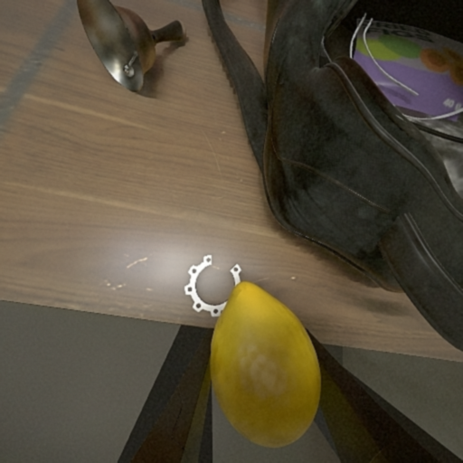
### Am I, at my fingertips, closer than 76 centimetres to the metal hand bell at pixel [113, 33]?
yes

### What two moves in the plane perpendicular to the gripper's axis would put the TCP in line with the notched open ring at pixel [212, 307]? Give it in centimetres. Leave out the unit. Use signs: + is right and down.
(-3.5, 3.0)

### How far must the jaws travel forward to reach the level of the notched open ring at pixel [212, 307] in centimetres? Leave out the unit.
4.7

